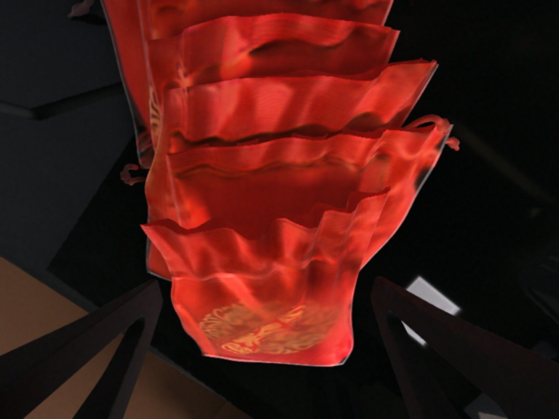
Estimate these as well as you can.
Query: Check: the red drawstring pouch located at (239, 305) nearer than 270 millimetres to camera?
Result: yes
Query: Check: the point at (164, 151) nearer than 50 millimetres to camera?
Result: no
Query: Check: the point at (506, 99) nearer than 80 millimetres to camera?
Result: no
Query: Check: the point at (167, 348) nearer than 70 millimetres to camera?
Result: no
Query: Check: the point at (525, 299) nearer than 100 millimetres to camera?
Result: no
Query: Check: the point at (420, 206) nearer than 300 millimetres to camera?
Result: yes
